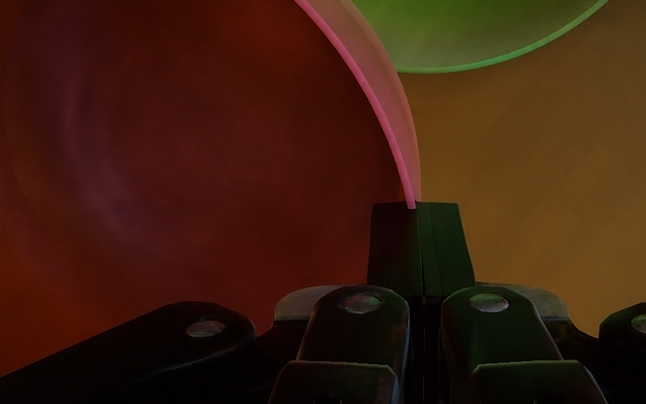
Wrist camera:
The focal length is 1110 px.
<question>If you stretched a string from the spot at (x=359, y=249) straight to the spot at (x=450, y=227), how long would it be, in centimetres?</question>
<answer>6.6 centimetres</answer>
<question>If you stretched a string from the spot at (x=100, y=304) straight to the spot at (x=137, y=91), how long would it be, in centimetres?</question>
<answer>5.2 centimetres</answer>
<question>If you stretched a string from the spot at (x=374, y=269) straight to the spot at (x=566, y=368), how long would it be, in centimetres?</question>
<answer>4.5 centimetres</answer>
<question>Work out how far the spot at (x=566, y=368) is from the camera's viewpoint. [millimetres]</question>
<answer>107 millimetres</answer>
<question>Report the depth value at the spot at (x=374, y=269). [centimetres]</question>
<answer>14.8 centimetres</answer>
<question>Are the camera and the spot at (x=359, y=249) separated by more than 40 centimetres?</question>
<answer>No</answer>
